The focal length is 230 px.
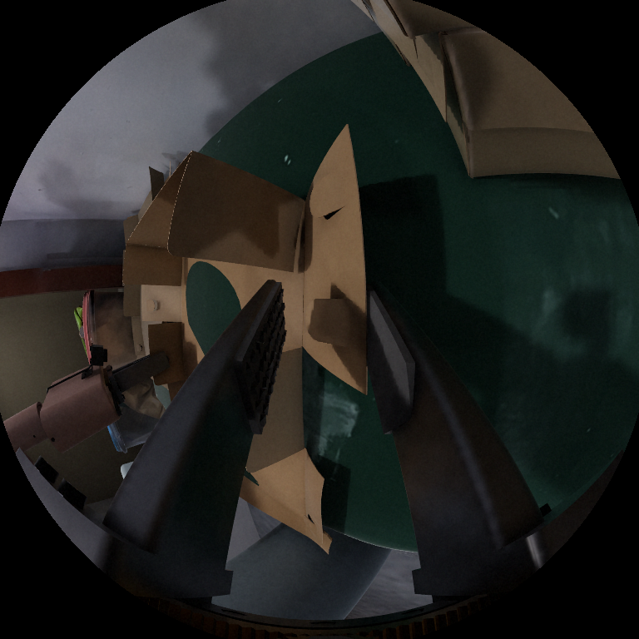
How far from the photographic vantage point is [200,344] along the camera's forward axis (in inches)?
10.61

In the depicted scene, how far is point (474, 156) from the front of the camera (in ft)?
0.225

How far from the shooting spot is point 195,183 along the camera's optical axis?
0.089m

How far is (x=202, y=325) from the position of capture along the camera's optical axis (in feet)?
0.854

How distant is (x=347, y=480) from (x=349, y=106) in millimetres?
295

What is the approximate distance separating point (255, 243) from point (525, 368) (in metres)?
0.166

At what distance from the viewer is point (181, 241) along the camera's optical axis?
0.092m

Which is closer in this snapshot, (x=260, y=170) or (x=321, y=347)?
(x=321, y=347)

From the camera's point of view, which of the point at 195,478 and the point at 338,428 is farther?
the point at 338,428

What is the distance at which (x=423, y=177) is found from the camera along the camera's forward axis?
0.105 m

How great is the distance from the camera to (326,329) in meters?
0.097

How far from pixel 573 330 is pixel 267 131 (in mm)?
292

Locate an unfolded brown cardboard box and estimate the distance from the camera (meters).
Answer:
[324,258], 0.107 meters

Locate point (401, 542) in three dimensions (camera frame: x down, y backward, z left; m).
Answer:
(0.192, -0.122, -0.071)

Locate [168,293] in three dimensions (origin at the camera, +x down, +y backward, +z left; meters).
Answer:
(-0.040, -0.297, 0.231)

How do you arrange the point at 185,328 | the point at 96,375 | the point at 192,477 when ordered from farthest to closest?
the point at 185,328 → the point at 96,375 → the point at 192,477

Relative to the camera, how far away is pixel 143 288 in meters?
0.295

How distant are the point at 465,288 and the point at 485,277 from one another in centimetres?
1.3
